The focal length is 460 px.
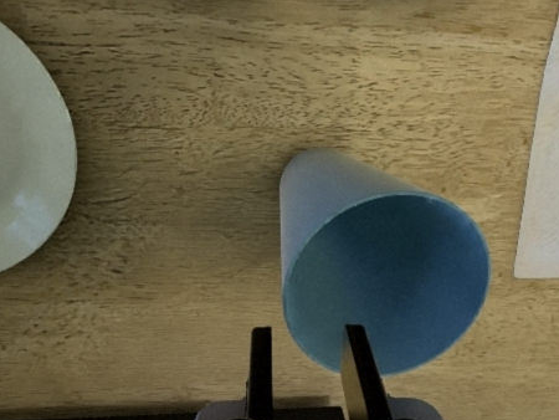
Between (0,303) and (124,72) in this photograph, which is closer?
(124,72)

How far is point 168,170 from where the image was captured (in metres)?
0.286

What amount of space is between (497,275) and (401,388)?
121mm

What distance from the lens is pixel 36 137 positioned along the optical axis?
0.845 feet

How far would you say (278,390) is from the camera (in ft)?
1.215

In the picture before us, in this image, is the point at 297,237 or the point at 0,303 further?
the point at 0,303

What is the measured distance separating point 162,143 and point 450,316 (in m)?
0.186

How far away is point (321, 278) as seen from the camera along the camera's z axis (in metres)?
0.257

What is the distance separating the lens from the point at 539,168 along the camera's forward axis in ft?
1.061

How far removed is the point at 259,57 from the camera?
0.267 metres

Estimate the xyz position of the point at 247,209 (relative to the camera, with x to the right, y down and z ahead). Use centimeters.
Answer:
(-2.2, -0.1, 30.5)

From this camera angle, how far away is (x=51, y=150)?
0.258 m

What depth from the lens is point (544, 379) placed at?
40.8 cm

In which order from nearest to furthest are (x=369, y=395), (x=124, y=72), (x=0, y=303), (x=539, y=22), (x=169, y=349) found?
(x=369, y=395) → (x=124, y=72) → (x=539, y=22) → (x=0, y=303) → (x=169, y=349)

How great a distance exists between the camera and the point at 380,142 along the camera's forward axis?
30.0cm

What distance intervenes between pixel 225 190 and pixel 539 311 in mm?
272

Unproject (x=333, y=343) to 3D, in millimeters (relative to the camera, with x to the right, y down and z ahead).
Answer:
(24, 61, 216)

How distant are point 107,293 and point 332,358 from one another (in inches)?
7.00

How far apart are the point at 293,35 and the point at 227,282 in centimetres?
17.2

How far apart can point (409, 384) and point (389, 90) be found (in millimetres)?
243

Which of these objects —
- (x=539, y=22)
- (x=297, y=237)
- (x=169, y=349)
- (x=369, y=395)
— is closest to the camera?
(x=369, y=395)

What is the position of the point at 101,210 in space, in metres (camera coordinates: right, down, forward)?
(-0.115, 0.000, 0.290)

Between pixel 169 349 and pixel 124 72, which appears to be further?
pixel 169 349
